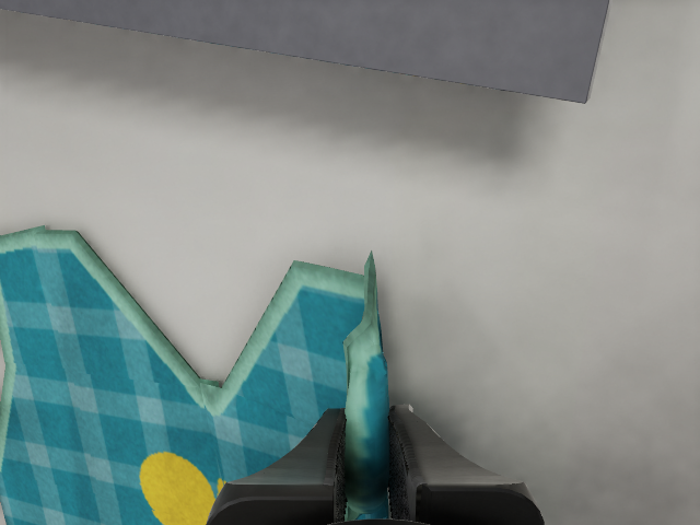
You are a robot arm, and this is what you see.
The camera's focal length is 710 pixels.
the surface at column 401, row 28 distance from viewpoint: 6.1 inches.
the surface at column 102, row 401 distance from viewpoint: 13.5 inches.
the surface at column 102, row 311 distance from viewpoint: 12.7 inches.
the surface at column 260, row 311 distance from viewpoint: 11.6 inches.
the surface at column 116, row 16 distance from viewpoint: 7.2 inches.
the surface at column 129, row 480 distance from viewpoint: 13.9 inches.
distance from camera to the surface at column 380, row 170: 10.0 inches.
